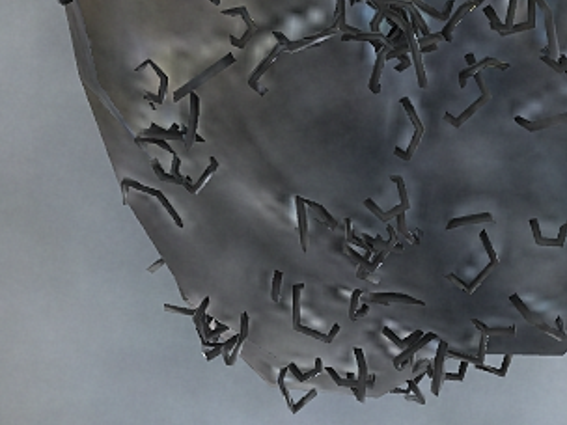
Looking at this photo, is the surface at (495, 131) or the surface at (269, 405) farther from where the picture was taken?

The surface at (269, 405) is farther.

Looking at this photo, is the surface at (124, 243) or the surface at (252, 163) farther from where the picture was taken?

The surface at (124, 243) is farther.

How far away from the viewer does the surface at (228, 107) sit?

Its depth is about 11.9 cm.

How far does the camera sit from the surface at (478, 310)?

It's about 12.6 cm away.

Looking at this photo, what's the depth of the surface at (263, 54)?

Roughly 11.7 cm.

